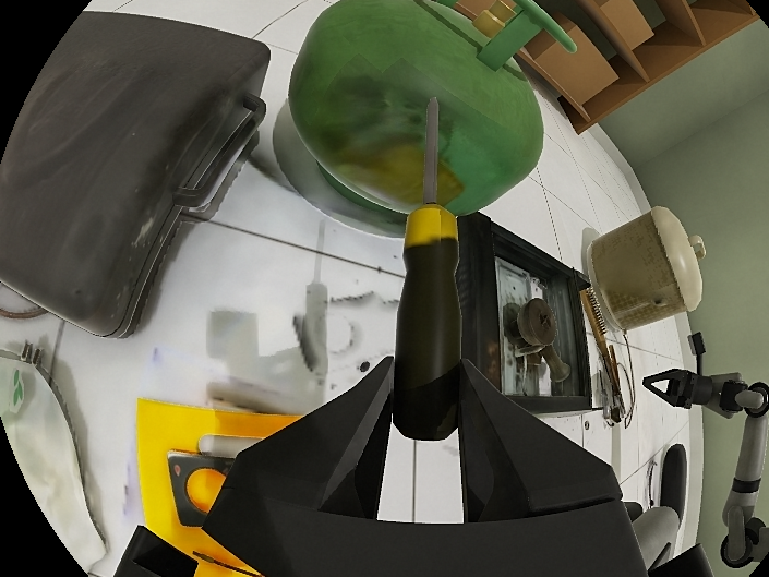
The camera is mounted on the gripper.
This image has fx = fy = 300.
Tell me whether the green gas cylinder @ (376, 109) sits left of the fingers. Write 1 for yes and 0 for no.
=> 1
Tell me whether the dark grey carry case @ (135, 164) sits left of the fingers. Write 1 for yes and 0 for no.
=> 1
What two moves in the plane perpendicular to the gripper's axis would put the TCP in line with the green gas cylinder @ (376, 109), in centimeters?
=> It's 4.0 cm left and 11.5 cm up.
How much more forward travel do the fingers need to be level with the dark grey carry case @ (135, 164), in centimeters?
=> 6.2 cm or so.
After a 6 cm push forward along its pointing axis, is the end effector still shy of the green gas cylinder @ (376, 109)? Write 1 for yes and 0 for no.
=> 1
